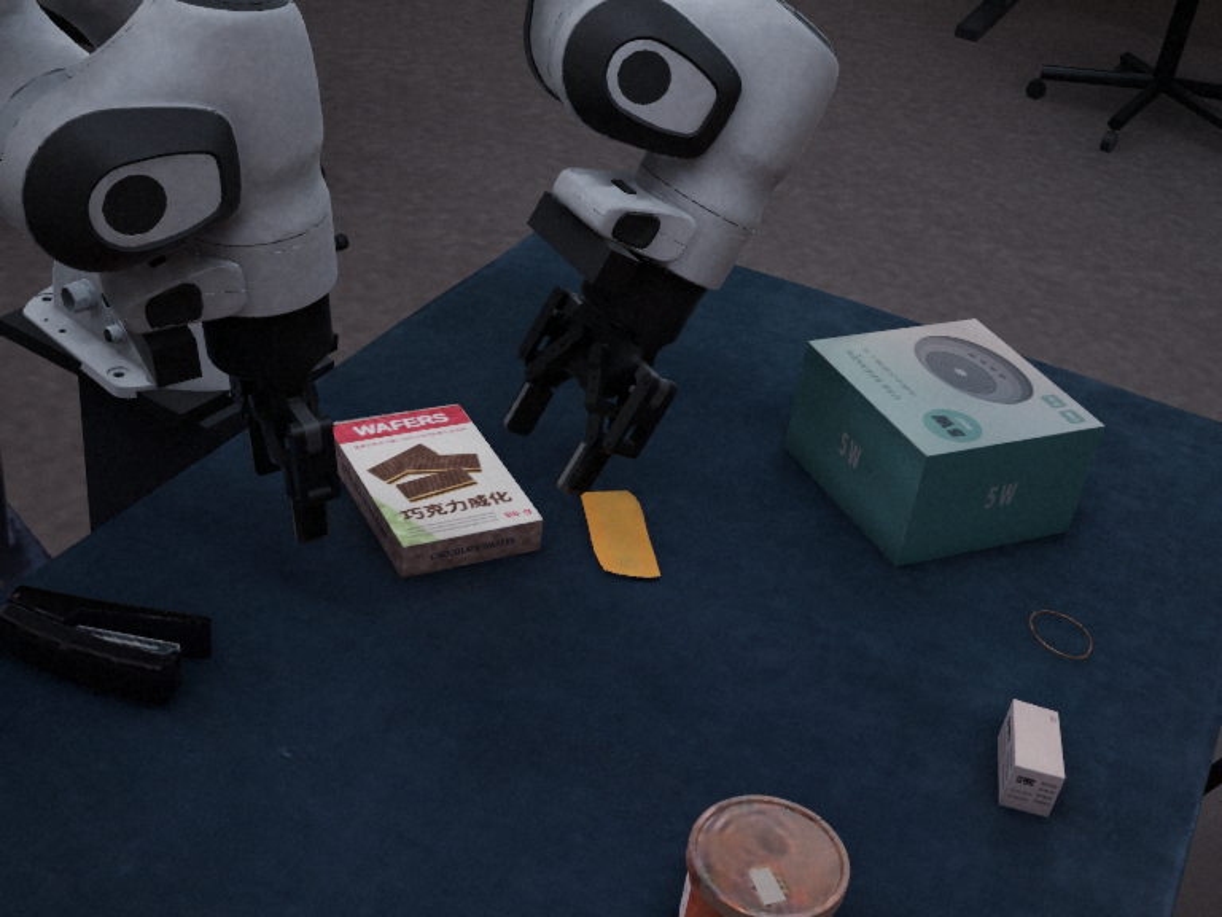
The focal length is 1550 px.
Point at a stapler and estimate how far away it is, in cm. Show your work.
Pixel: (136, 655)
Opposite edges: (95, 690), (111, 601)
Span in pixels = √((111 - 95)² + (690 - 601)²) = 90 px
True span ≈ 5.5 cm
Distance from the camera = focal length × true span / span in pixels = 1550 × 5.5 / 90 = 94.7 cm
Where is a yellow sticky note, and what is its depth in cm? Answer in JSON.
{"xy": [614, 540], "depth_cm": 108.5}
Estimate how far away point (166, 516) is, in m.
1.051
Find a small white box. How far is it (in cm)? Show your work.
Pixel: (1036, 785)
Opposite edges: (1031, 703), (1031, 813)
Span in pixels = 813 - 703 = 110 px
True span ≈ 6.8 cm
Distance from the camera = focal length × true span / span in pixels = 1550 × 6.8 / 110 = 95.8 cm
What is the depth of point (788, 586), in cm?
106.9
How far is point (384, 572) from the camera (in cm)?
102.9
